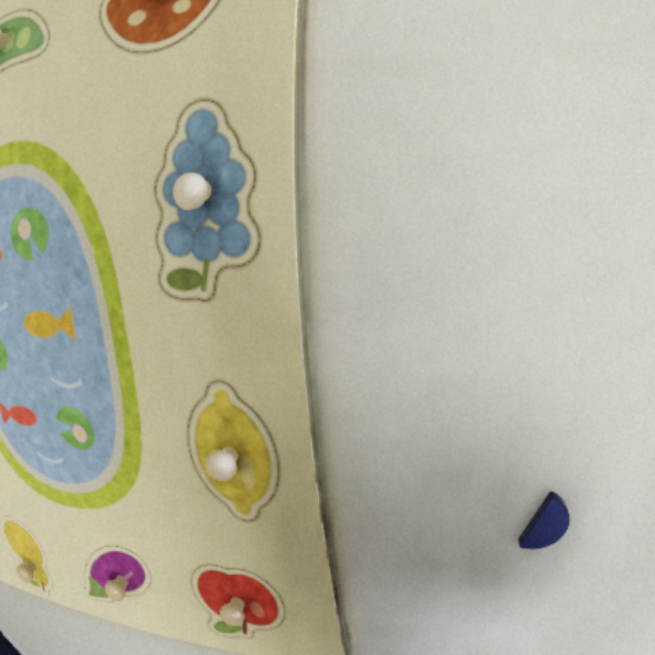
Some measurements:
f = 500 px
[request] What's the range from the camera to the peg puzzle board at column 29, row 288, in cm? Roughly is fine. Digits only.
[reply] 17
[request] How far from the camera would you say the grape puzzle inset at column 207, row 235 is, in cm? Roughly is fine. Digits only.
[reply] 15
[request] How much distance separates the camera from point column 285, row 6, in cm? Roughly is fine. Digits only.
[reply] 12
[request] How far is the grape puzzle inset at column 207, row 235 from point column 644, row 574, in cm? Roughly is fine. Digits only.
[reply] 20
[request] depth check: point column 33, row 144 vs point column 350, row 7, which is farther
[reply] point column 33, row 144
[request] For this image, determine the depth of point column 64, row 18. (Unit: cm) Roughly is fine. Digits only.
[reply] 14
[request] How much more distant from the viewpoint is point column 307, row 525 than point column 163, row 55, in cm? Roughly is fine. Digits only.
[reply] 3
